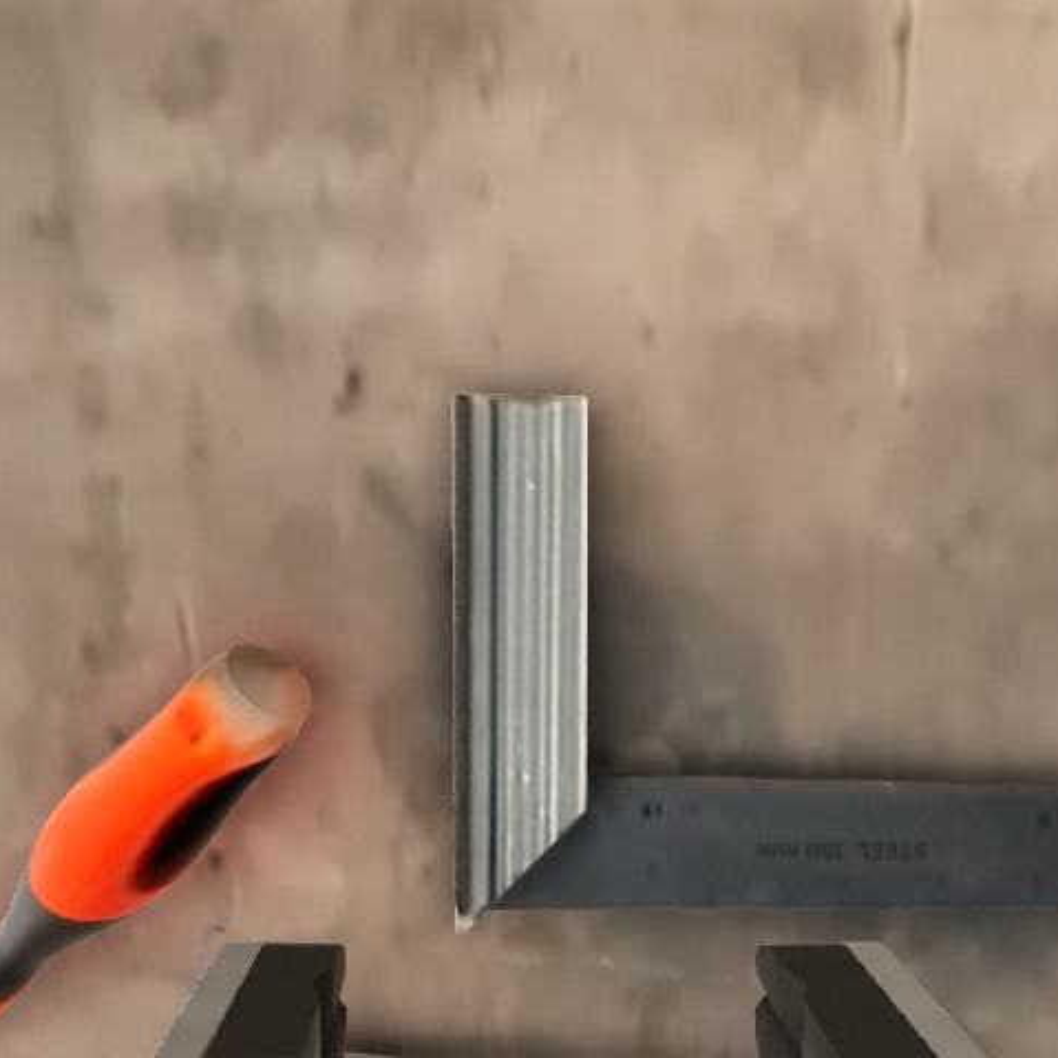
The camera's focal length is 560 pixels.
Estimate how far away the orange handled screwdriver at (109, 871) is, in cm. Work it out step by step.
Actual span: about 2.9 cm
Edges: (53, 815), (145, 907)
Apparent span = sqrt((145 - 53)^2 + (907 - 815)^2) = 130 px
Distance from the camera = focal length * actual span / apparent span = 560 * 2.9 / 130 = 12.5 cm
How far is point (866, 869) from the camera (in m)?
0.146
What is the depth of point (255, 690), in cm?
12.0
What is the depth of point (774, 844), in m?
0.145
